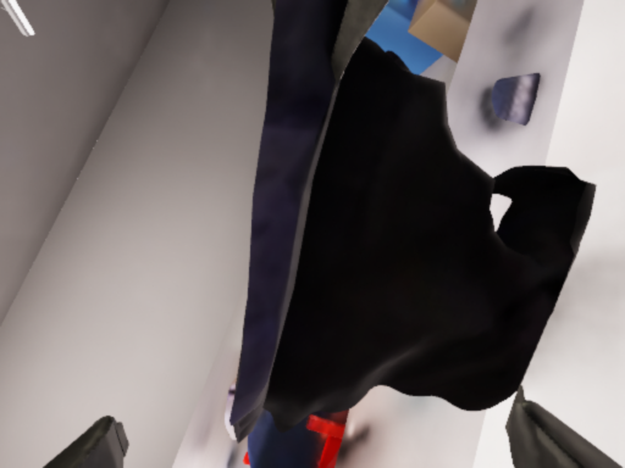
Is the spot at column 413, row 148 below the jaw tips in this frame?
No.
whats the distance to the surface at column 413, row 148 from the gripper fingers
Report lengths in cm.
24.0 cm.
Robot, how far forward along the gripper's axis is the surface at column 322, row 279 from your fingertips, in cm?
18.6 cm.
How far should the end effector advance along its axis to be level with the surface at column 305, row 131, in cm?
10.7 cm.
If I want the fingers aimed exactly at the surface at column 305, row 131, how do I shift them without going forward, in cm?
Left 0.3 cm; up 4.6 cm.
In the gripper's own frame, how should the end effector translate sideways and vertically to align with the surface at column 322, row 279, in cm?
Right 0.8 cm; down 8.4 cm.
